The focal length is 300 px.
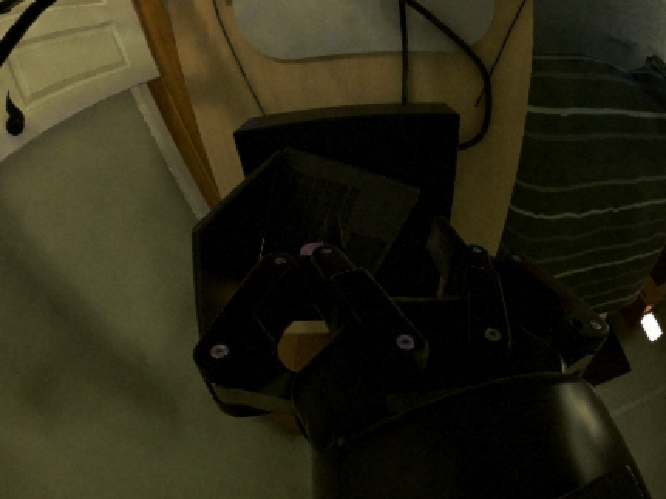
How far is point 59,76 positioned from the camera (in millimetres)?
596

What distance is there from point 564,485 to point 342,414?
1.91 inches

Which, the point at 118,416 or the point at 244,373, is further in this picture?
the point at 118,416

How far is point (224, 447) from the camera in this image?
132.9 cm

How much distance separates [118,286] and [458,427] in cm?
128.0

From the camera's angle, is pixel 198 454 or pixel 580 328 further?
pixel 198 454

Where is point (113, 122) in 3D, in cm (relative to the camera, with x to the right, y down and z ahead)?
(-96.8, -57.3, 100.6)

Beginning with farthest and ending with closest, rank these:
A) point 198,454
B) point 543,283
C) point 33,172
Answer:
1. point 198,454
2. point 33,172
3. point 543,283

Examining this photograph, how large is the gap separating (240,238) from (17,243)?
85.0 centimetres

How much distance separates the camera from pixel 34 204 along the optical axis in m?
0.63

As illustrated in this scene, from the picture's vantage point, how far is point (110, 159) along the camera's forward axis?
99.3cm

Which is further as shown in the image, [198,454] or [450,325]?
[198,454]

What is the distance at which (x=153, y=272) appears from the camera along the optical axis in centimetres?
119.0

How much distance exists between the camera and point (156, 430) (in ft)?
3.10

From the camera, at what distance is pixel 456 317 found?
8.8cm

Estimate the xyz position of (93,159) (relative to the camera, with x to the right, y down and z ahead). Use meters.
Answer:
(-0.953, -0.370, 0.900)

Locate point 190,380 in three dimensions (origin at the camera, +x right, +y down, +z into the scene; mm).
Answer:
(-697, 632, 1257)

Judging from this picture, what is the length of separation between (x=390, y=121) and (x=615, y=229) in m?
1.66

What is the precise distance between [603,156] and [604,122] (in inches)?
6.41

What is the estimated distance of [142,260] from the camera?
44.69 inches

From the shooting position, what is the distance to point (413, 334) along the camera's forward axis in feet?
0.24

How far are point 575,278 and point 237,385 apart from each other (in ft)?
6.61

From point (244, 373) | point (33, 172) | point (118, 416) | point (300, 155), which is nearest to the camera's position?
point (244, 373)
